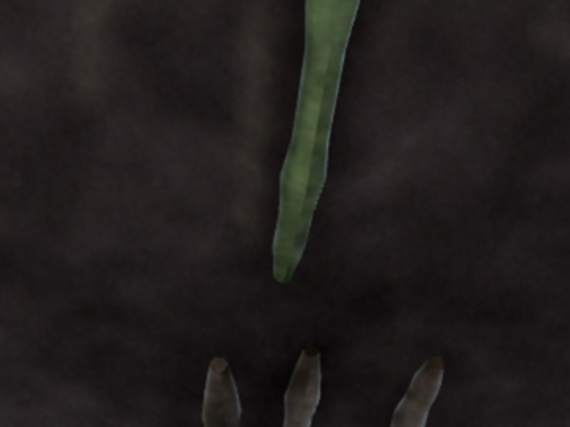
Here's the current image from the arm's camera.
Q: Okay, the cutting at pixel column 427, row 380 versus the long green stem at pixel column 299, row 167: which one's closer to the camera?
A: long green stem
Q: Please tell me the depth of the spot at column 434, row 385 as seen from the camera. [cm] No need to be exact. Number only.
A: 15
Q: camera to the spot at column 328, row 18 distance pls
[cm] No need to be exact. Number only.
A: 10
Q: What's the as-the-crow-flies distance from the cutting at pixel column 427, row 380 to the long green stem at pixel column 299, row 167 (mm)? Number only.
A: 55
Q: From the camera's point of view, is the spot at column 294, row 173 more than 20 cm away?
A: no
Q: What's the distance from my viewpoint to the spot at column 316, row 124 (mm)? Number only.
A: 108
